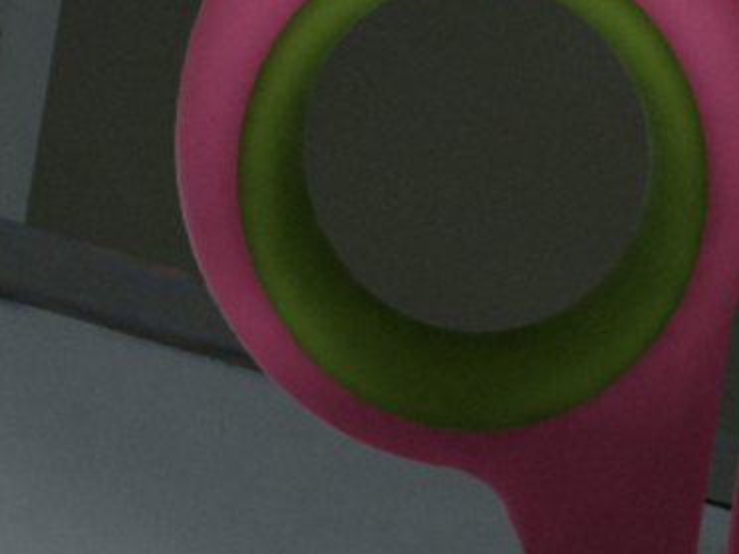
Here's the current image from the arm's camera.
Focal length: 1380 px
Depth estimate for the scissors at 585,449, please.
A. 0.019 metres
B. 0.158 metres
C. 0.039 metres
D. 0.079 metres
D
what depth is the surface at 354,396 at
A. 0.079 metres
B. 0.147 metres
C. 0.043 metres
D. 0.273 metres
A
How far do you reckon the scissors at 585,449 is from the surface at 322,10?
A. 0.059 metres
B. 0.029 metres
B
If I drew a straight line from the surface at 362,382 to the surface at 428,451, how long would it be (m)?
0.006 metres
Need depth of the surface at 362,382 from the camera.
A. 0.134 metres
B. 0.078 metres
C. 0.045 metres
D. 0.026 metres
B
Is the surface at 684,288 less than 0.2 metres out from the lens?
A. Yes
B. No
A
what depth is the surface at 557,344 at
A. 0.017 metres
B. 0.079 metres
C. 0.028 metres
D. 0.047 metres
B
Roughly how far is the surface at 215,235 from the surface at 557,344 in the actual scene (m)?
0.020 metres
